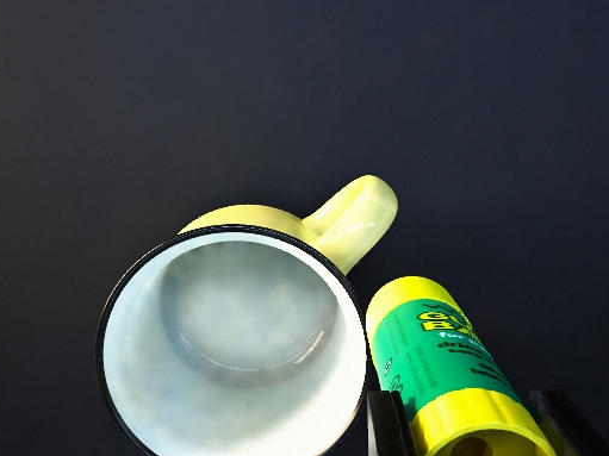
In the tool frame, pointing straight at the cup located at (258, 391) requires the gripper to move down.
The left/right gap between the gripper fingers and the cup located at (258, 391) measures 6 centimetres left.
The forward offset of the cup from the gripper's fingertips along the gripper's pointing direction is 17 centimetres.
